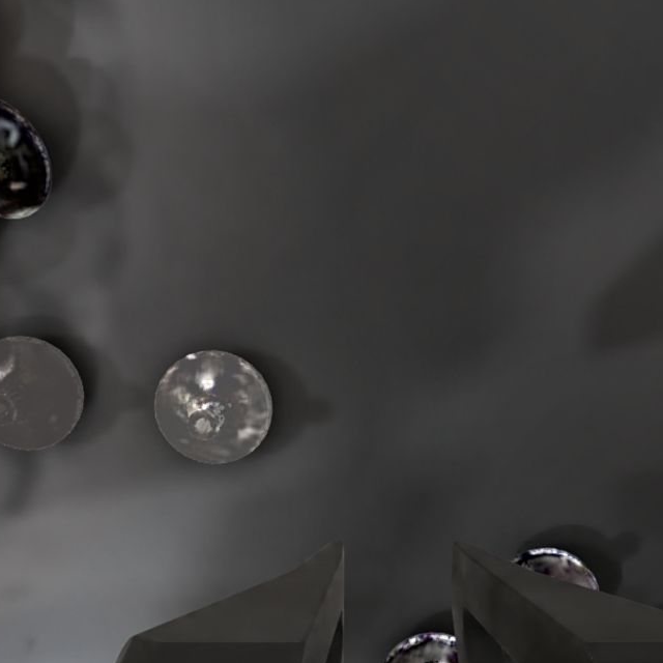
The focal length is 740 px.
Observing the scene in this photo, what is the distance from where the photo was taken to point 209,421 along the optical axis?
17.9 centimetres

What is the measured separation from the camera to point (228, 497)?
0.669 ft

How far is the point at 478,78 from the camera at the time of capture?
17.9 cm

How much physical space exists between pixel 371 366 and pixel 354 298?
0.73 inches

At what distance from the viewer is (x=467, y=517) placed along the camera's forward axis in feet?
0.67

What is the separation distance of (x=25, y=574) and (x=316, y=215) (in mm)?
129

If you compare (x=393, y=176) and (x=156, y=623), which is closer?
(x=393, y=176)

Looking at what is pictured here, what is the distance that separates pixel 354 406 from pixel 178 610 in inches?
3.08

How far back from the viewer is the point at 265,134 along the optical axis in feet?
0.60

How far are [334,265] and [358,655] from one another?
0.369 feet

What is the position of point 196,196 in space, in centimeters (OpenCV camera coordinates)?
(-3.4, -3.4, 18.7)

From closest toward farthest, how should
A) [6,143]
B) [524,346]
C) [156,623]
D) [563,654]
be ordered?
[563,654]
[6,143]
[524,346]
[156,623]

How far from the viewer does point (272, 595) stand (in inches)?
3.87

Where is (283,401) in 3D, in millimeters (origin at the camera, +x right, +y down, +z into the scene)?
(-13, 19, 198)

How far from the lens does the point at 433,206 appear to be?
186mm

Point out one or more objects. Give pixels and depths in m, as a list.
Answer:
- knob [230, 416]: 0.187 m

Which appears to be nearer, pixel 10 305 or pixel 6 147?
pixel 6 147

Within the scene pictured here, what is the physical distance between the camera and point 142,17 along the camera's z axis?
0.585 feet
